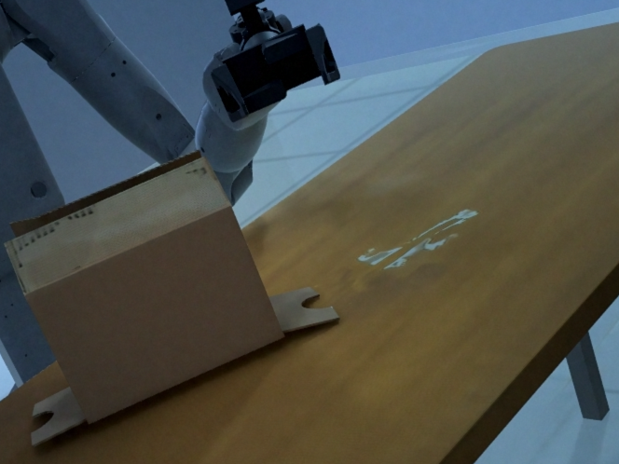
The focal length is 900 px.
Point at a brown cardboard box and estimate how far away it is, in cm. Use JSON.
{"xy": [133, 285], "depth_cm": 81.3}
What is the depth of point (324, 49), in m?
1.016
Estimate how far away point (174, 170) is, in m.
0.821
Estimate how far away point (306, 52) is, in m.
1.044
